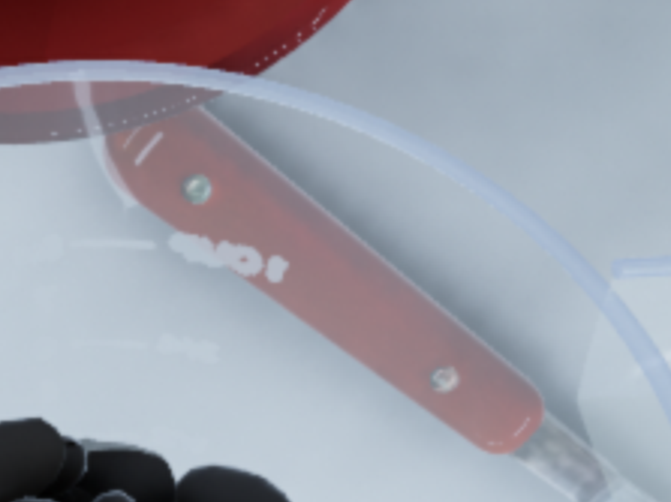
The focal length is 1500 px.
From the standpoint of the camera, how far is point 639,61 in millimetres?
240

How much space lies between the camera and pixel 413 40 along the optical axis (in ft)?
0.768

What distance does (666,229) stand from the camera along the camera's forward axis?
252 millimetres

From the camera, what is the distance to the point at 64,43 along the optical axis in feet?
0.514

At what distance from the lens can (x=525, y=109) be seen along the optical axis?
0.790 feet

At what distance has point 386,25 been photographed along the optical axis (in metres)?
0.232
